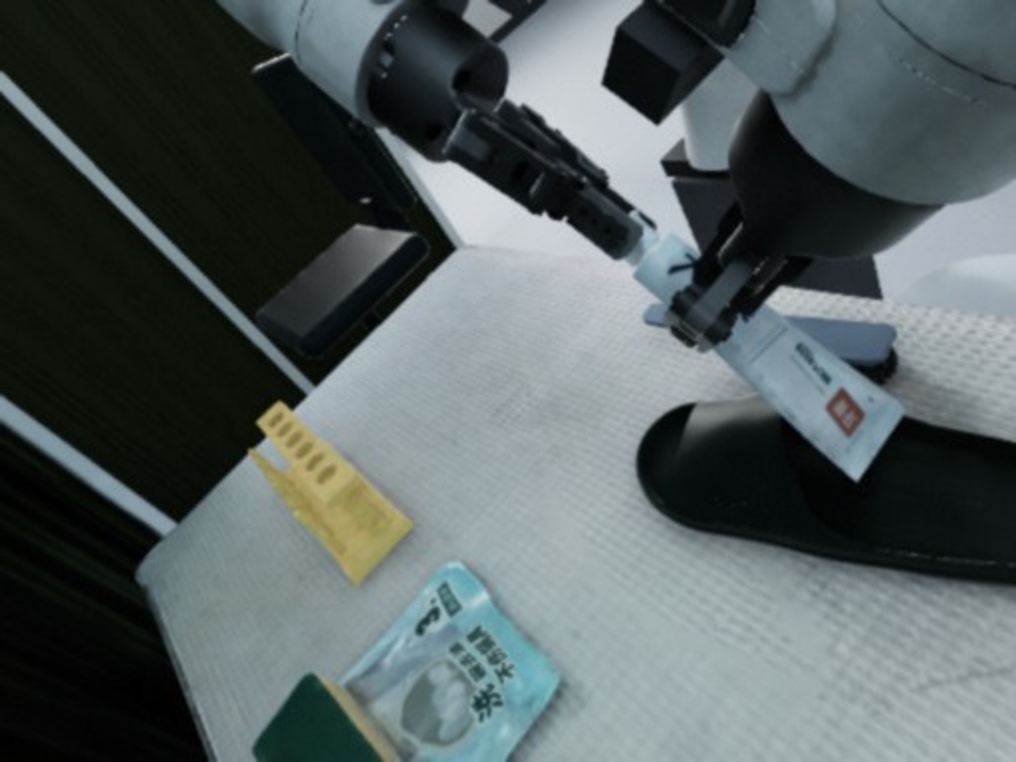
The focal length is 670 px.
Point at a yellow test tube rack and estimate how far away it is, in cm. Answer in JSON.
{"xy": [336, 512], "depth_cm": 67.8}
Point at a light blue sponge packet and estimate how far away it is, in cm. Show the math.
Position in the image: (489, 697)
Endpoints: (387, 750), (511, 625)
Span in the image = sqrt((511 - 387)**2 + (750 - 625)**2) = 176 px
True span ~ 11.5 cm
Distance = focal length * true span / span in the image = 670 * 11.5 / 176 = 43.8 cm
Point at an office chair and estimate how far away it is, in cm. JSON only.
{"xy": [350, 169], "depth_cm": 177.7}
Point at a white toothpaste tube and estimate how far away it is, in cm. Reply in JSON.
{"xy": [782, 372], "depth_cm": 35.0}
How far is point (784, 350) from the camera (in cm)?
35.2
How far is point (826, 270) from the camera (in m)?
0.827
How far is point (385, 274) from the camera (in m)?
1.710
